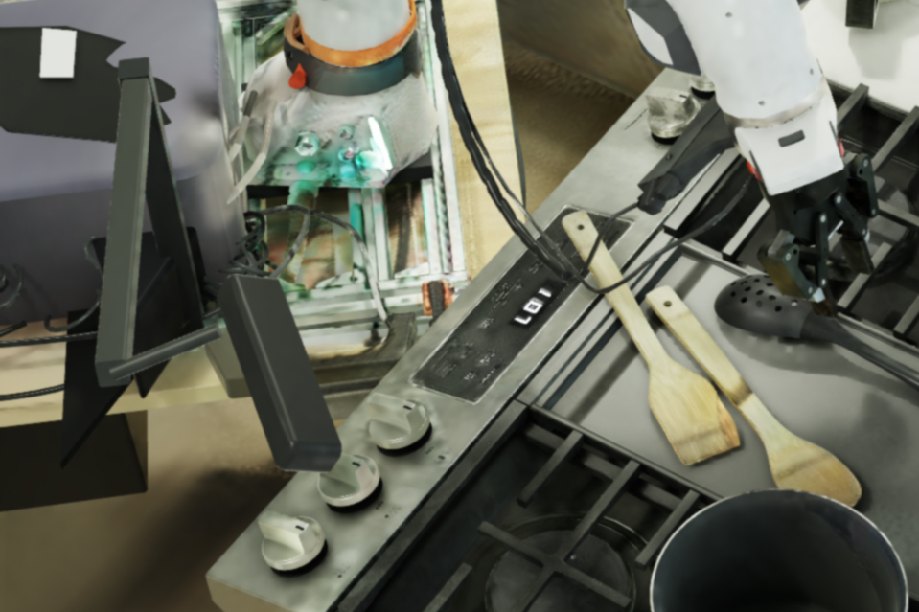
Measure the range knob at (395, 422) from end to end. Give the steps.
Real span ≈ 5.3 cm
Edges: (370, 418), (427, 429)
Apparent span = √((427 - 370)² + (429 - 418)²) = 58 px
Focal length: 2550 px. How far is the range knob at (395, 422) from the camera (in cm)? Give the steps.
Depth = focal length × real span / apparent span = 2550 × 5.3 / 58 = 233.0 cm
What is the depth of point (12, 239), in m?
2.45
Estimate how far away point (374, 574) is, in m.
2.10
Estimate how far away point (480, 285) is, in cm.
236.9
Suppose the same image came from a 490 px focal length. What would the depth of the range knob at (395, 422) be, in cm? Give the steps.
Depth = focal length × real span / apparent span = 490 × 5.3 / 58 = 44.8 cm
